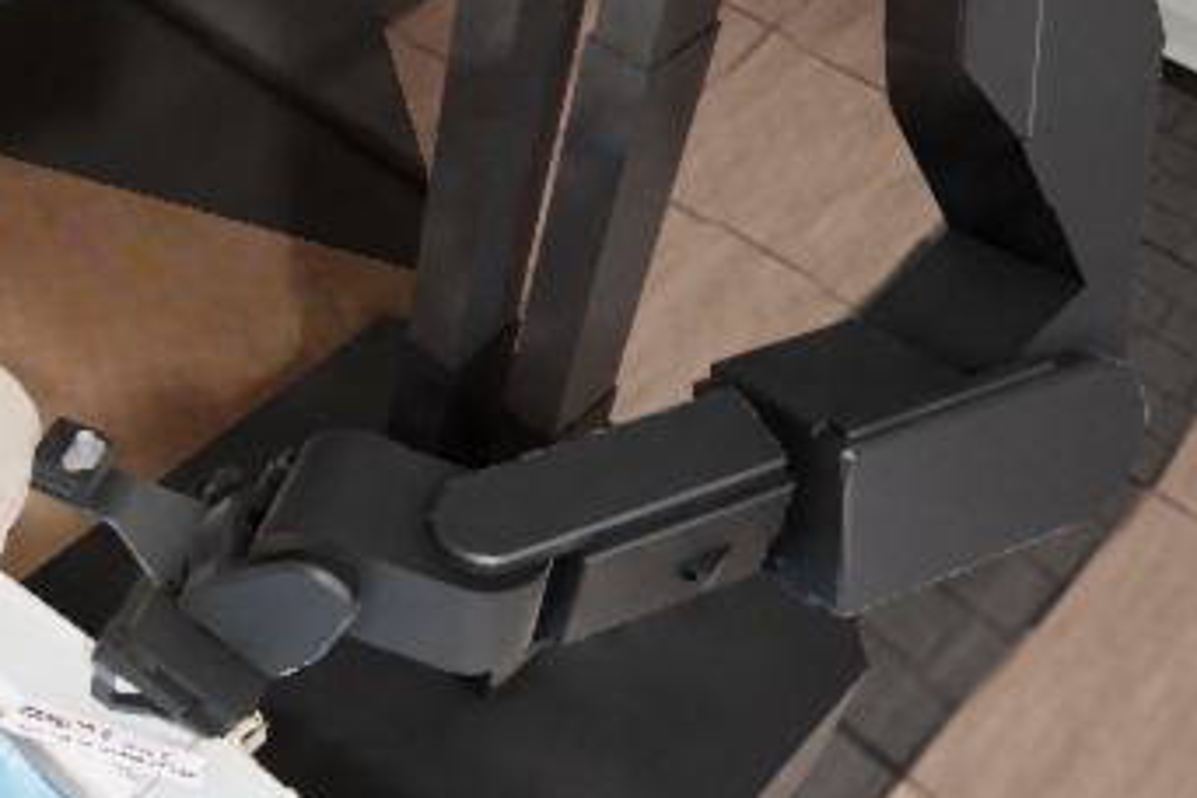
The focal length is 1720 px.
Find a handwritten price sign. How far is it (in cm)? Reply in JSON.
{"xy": [194, 768], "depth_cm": 86.0}
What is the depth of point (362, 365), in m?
1.724
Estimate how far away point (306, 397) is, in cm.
168.8
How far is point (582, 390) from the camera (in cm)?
121.7
